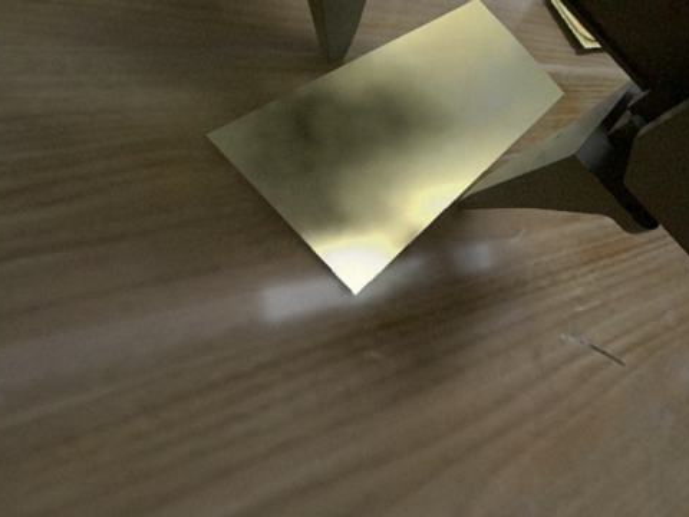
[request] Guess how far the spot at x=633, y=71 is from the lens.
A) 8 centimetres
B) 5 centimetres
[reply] A) 8 centimetres
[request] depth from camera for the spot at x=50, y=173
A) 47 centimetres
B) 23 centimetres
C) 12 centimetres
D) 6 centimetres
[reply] C) 12 centimetres
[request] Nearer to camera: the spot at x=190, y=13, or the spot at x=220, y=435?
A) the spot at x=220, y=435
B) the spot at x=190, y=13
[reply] A) the spot at x=220, y=435
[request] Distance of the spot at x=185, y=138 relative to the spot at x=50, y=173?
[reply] 4 centimetres
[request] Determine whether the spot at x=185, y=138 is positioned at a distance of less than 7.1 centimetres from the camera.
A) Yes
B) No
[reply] B) No
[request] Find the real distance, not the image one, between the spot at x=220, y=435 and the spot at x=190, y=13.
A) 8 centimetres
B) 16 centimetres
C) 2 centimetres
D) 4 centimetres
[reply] B) 16 centimetres
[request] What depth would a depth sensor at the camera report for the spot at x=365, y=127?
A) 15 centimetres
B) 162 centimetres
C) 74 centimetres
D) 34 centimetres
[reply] A) 15 centimetres
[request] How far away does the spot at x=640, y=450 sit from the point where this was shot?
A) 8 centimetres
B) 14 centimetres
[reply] B) 14 centimetres
